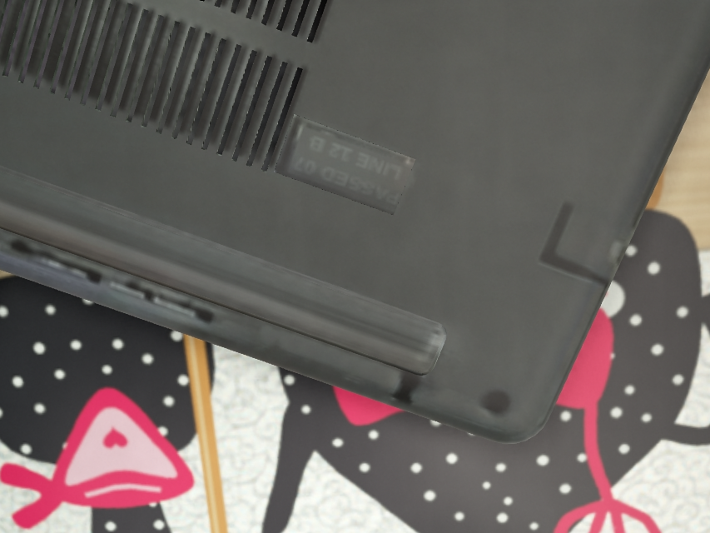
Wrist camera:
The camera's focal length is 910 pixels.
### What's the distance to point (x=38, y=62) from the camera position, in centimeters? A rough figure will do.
approximately 17 cm

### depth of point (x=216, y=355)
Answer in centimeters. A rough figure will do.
approximately 21 cm

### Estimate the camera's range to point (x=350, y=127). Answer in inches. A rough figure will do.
approximately 7 in

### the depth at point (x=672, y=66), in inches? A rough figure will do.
approximately 7 in

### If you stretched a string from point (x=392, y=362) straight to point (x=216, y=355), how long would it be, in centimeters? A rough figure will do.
approximately 5 cm

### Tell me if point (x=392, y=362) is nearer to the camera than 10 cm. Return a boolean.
false

